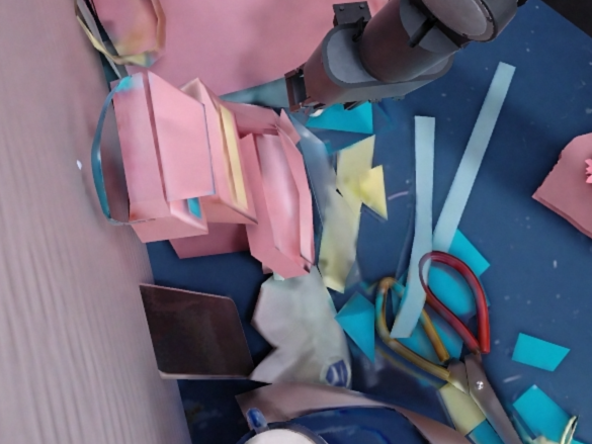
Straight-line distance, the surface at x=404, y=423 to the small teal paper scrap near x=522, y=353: 11.8 centimetres.
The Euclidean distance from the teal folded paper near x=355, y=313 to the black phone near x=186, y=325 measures 15.4 centimetres.
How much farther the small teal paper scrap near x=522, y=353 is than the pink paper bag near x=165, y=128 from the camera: 13.9 centimetres.
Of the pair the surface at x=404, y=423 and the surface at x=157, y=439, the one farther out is the surface at x=404, y=423.
